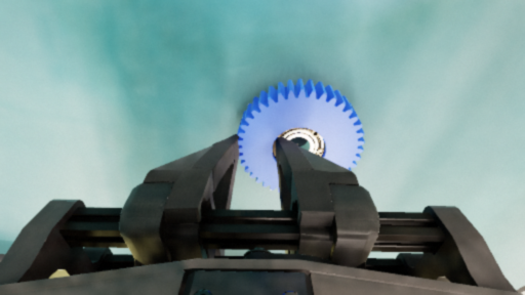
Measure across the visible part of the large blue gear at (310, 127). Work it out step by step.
Physical size ≈ 7.7 cm
Edges: (239, 149), (356, 114)
Size in pixels = √((356 - 239)² + (149 - 114)²) = 122 px
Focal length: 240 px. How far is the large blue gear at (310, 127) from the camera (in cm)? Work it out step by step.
Depth = focal length · physical size / size in pixels = 240 · 7.7 / 122 = 15.1 cm
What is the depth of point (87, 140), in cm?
20.4
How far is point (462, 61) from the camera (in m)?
0.154
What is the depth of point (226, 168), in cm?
12.3
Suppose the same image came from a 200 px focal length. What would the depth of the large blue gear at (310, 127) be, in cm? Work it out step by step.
Depth = focal length · physical size / size in pixels = 200 · 7.7 / 122 = 12.6 cm
